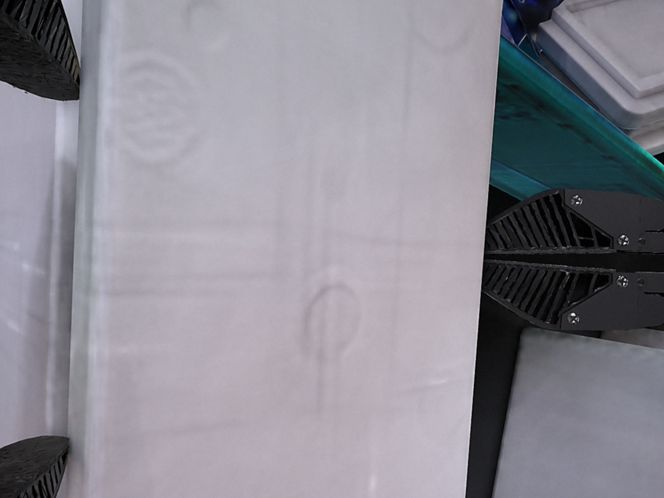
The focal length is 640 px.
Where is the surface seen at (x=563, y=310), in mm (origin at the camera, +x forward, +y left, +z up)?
(262, -95, -25)

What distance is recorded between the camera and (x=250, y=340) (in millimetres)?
191

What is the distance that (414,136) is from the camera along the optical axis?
0.228 m

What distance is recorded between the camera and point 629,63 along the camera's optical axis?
0.535 m

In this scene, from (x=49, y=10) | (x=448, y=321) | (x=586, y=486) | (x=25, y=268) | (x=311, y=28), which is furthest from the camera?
(x=586, y=486)

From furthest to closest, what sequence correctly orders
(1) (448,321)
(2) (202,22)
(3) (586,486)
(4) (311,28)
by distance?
(3) (586,486)
(1) (448,321)
(4) (311,28)
(2) (202,22)

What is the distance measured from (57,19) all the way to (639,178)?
46.6cm

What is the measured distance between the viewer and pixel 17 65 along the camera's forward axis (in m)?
0.154

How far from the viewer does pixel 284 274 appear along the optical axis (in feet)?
0.646

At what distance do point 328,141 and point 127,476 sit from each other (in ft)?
0.374

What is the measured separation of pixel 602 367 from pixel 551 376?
0.054 meters

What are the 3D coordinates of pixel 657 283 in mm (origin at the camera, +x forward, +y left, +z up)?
(258, -132, -14)

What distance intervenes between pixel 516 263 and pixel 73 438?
18.0cm

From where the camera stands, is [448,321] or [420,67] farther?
[448,321]

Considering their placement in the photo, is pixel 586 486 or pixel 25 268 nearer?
pixel 25 268

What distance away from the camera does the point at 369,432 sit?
22.7cm

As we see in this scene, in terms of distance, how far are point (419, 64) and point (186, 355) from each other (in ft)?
0.422

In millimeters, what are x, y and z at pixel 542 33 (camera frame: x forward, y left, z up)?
(557, -184, 188)

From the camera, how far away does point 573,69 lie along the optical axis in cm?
53.8

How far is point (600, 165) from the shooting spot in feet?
1.626

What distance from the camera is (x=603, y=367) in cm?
61.9

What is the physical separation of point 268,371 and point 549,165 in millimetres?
400

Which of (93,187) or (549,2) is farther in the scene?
(549,2)
